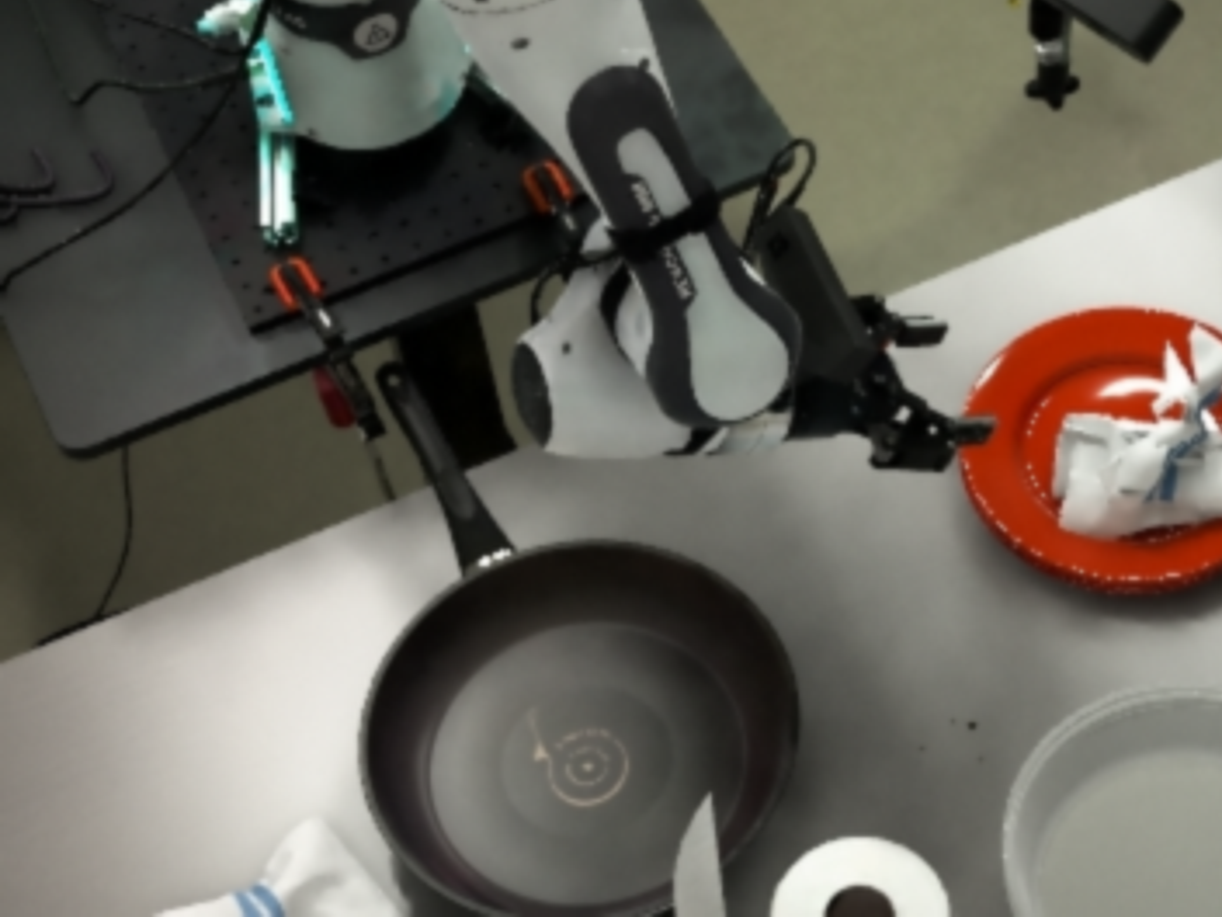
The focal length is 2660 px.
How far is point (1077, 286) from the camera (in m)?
2.183
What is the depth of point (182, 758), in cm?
194.0
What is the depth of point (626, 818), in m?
1.901
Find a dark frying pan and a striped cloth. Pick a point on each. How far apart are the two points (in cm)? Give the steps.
Dark frying pan: pixel (574, 804), depth: about 190.8 cm
Striped cloth: pixel (1130, 477), depth: about 196.7 cm
Difference in the image plane: about 46.6 cm
Depth difference = 196.7 - 190.8 = 5.9 cm
Total distance = sqrt(difference in the image plane^2 + depth difference^2) = sqrt(46.6^2 + 5.9^2) = 47.0 cm
